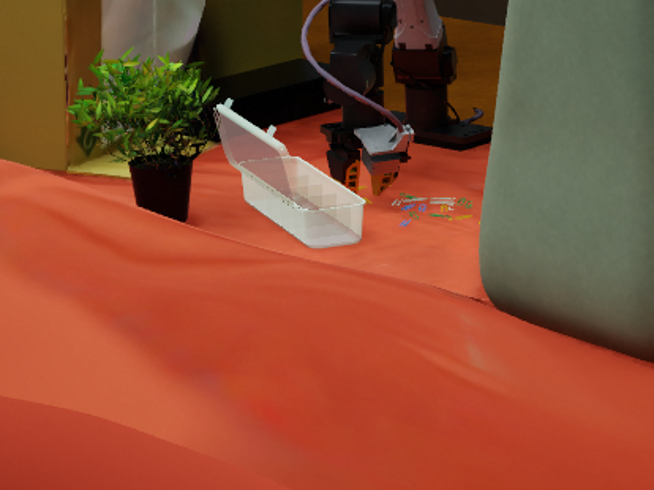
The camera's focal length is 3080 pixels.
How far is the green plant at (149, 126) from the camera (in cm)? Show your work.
Actual span ≈ 17.8 cm
Opposite edges: (76, 102), (205, 146)
Apparent span = √((205 - 76)² + (146 - 102)²) = 136 px
Distance from the camera = focal length · actual span / apparent span = 3080 · 17.8 / 136 = 403.1 cm
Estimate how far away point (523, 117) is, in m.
3.496
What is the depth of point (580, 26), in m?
3.387
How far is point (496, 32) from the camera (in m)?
5.225
